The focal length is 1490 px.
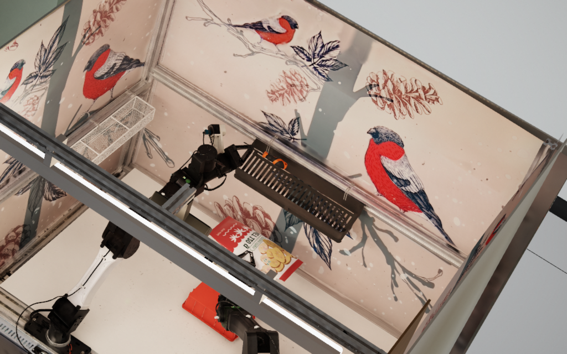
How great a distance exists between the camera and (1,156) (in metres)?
4.110

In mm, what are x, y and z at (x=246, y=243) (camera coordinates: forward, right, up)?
(4367, -109, -194)

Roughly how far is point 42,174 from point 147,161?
138.7 cm

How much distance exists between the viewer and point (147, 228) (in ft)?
11.386

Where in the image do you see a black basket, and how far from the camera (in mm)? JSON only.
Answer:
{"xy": [354, 208], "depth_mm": 4497}

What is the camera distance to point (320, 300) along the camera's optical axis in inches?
185.94

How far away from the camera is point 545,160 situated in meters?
4.048

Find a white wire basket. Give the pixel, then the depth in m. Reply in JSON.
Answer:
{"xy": [82, 142], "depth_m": 4.414}

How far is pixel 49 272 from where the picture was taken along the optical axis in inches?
177.64

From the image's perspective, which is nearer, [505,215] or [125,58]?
[505,215]

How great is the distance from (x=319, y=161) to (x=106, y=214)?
46.82 inches

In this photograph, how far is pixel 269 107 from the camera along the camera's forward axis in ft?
14.931

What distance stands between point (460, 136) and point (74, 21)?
1.129 m

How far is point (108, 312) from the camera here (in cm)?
446.6

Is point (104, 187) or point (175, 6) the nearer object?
point (104, 187)

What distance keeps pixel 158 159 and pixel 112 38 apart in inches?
26.73

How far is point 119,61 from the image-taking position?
447.5 centimetres

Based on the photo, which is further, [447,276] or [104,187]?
[447,276]

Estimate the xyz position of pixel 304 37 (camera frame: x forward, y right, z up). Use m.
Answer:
(4.337, 0.062, 0.406)
